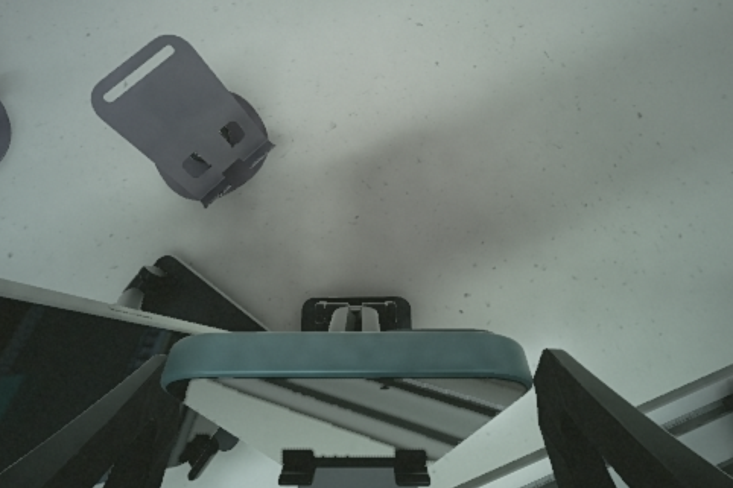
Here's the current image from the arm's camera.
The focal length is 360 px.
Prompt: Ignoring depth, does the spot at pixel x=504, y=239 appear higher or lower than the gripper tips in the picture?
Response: higher

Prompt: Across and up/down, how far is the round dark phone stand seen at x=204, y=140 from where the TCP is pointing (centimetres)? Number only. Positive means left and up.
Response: [+8.9, +1.7]

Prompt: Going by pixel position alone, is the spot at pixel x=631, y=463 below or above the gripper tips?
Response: below

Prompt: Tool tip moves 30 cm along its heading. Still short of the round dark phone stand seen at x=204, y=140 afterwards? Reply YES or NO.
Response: NO

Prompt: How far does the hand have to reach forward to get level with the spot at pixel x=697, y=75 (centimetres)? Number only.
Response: 22.2

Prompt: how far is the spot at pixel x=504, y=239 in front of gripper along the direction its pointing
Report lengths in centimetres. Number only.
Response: 14.0

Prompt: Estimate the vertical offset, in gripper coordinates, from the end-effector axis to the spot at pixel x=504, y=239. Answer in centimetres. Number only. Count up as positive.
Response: -5.3

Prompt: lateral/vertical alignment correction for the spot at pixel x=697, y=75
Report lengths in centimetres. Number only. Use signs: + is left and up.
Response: [-25.7, +4.1]

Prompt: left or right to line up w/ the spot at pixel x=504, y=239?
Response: right

